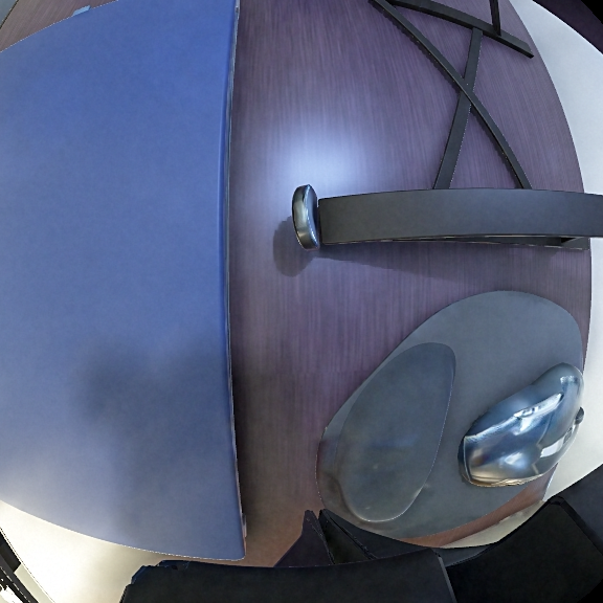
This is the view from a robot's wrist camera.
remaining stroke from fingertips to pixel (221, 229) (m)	0.037
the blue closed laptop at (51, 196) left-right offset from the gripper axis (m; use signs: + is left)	0.122
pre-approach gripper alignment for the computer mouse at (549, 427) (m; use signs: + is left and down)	[-0.141, -0.008]
